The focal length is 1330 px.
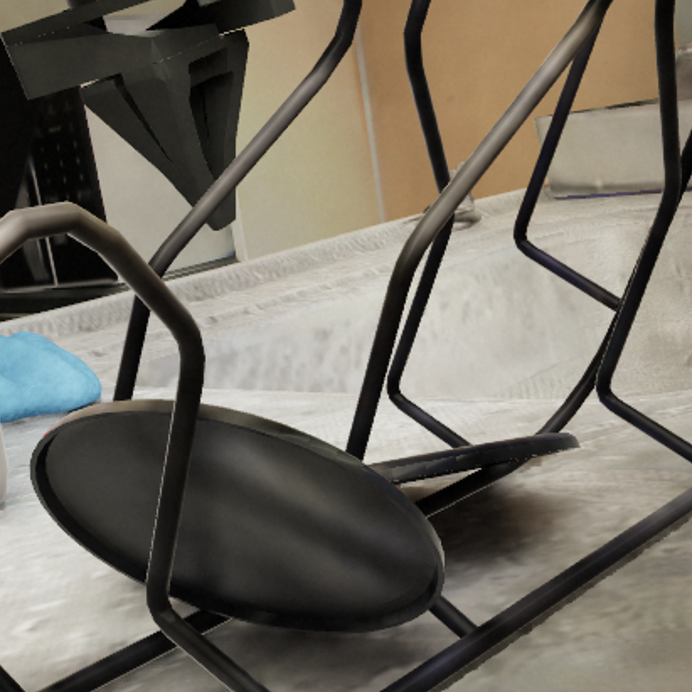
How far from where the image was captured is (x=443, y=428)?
0.33 metres

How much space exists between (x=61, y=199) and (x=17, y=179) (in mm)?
70

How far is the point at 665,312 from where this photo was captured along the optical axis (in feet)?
2.88

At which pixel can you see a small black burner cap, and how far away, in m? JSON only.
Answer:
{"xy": [253, 553], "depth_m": 0.227}

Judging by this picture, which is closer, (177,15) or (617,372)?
(177,15)

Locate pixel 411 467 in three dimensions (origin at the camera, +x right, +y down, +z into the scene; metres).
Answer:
(0.012, 0.022, 0.239)

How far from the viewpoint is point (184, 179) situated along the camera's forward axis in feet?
1.81

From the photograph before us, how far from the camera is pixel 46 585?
0.29 m

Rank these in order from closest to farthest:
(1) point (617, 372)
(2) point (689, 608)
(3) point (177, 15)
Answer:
(2) point (689, 608) → (3) point (177, 15) → (1) point (617, 372)

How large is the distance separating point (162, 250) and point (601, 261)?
68.7 centimetres

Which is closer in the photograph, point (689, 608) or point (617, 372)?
point (689, 608)

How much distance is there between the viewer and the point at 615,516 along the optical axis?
28.6 centimetres

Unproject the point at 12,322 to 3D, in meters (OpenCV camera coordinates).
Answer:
(-0.170, -0.012, 0.690)

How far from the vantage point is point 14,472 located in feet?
1.33

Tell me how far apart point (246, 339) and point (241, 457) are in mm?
481

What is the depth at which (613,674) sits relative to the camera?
8.21 inches

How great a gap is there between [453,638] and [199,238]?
4.189 ft

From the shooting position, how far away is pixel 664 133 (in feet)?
0.88
